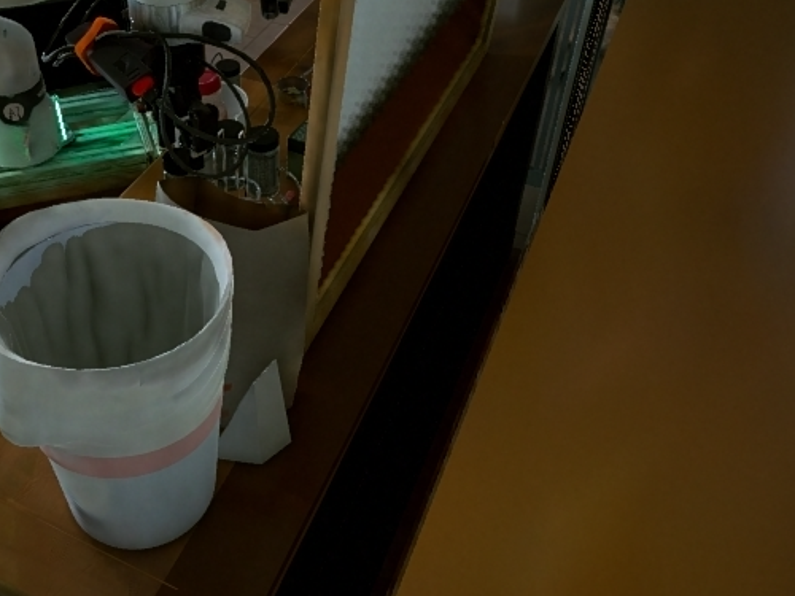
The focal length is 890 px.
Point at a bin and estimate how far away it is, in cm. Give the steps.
Pixel: (72, 323)
Endpoints: (89, 535), (108, 198)
Span in the image = sqrt((108 - 89)^2 + (535 - 198)^2) = 338 px
Physical span: about 35.6 cm
Depth = focal length * physical span / span in the image = 890 * 35.6 / 338 = 93.7 cm
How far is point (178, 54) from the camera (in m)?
0.965
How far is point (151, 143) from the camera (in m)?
1.668
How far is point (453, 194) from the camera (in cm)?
142.2
